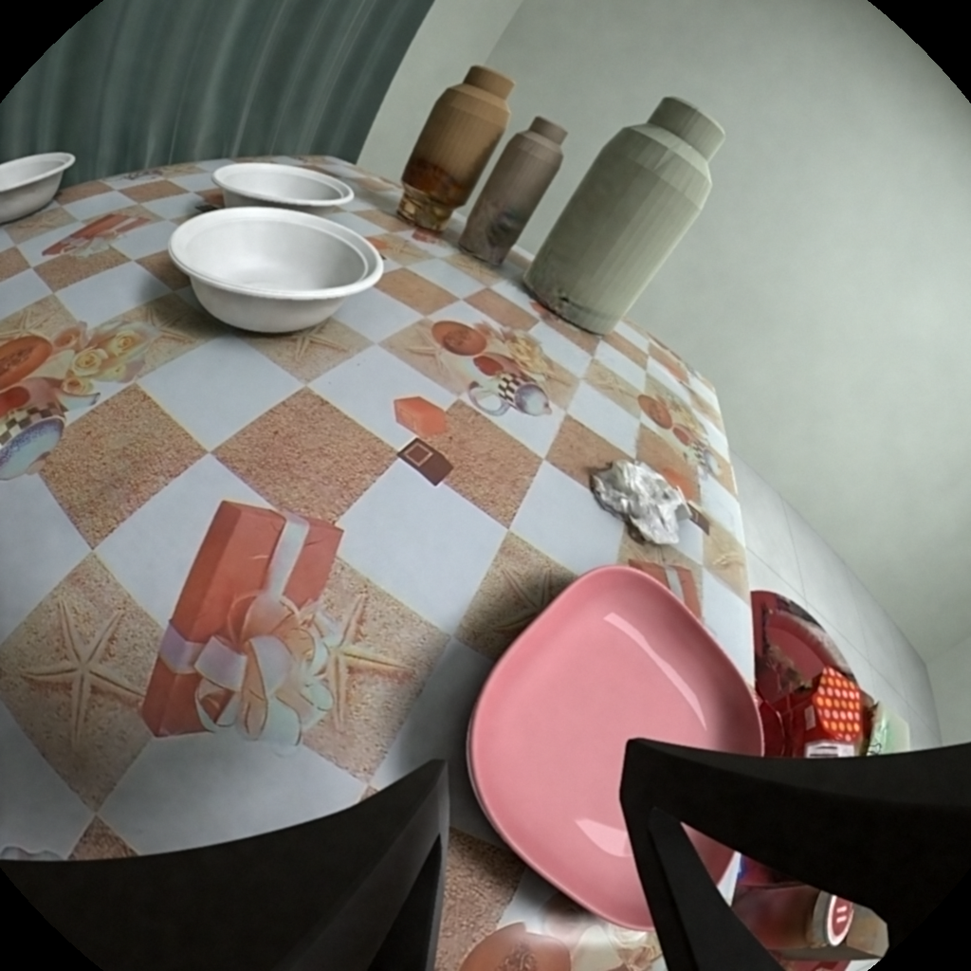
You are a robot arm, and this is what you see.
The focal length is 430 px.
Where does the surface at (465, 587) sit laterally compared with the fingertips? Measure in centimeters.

Left 1.8 centimeters.

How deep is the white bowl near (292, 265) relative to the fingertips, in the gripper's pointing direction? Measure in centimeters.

Approximately 18.3 centimeters.

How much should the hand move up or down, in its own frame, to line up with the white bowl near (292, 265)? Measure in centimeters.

Up 22.6 centimeters.

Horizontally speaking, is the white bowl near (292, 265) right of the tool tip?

No.

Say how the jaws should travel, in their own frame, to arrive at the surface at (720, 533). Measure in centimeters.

Right 18.3 centimeters, then up 3.0 centimeters, then forward 24.6 centimeters.

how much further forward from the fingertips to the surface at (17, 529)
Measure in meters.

Approximately 0.025 meters.

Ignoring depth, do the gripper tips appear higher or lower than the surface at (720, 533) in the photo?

Lower.

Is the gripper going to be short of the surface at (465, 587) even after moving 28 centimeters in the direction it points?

No.

